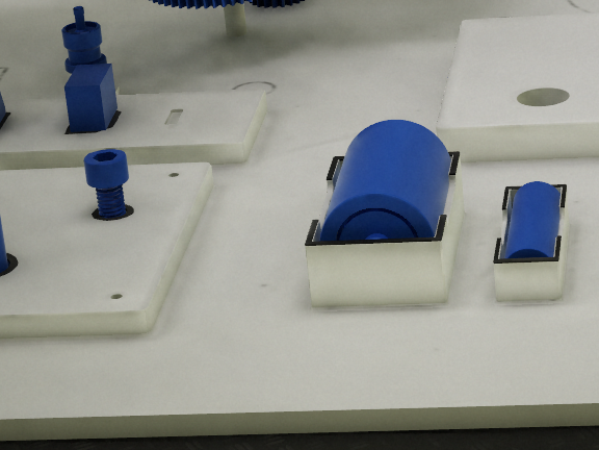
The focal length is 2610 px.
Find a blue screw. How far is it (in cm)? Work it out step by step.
Position in the image: (111, 168)
Edges: (104, 150), (112, 217)
Size in the image = sqrt((112 - 104)^2 + (217 - 150)^2) = 67 px
True size ≈ 2.0 cm
Distance = focal length * true size / size in the image = 2610 * 2.0 / 67 = 77.9 cm
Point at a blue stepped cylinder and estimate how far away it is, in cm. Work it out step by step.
Position in the image: (85, 48)
Edges: (63, 41), (101, 34)
Size in the image = sqrt((101 - 63)^2 + (41 - 34)^2) = 39 px
True size ≈ 1.3 cm
Distance = focal length * true size / size in the image = 2610 * 1.3 / 39 = 87.0 cm
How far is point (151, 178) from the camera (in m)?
0.81
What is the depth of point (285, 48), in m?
0.94
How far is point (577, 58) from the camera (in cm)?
86.6
